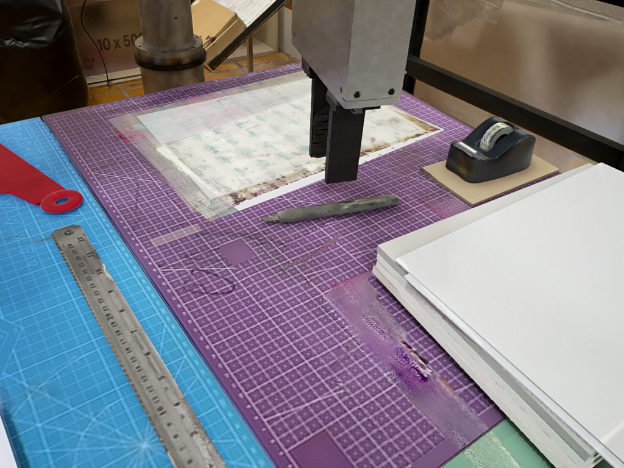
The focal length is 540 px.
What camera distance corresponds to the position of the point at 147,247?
48.0cm

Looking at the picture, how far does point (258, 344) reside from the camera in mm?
398

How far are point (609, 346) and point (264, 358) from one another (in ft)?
0.769

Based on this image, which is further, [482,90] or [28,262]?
[482,90]

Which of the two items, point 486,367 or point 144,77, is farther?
point 144,77

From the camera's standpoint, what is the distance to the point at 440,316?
387 millimetres

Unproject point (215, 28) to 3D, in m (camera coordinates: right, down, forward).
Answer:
(-0.302, -0.642, 1.674)

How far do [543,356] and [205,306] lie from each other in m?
0.249

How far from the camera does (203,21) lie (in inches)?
68.13

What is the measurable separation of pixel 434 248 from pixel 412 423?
0.139 meters

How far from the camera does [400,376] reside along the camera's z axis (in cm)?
38.0

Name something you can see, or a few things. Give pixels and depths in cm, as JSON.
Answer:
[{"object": "black tape dispenser", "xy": [465, 157], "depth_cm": 57.1}, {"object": "stained translucent mat", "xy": [239, 155], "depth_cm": 60.6}, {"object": "beige board", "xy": [536, 169], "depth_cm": 60.9}, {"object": "steel ruler", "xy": [162, 408], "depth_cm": 35.0}, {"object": "grey utility knife", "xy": [366, 204], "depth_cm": 53.1}]

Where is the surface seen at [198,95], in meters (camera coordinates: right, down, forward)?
(-0.155, -0.189, 0.733)

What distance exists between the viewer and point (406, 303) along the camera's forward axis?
16.53 inches

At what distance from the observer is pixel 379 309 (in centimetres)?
43.1

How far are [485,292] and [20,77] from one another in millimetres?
2167

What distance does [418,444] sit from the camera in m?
0.340

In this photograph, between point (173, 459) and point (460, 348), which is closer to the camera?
point (173, 459)
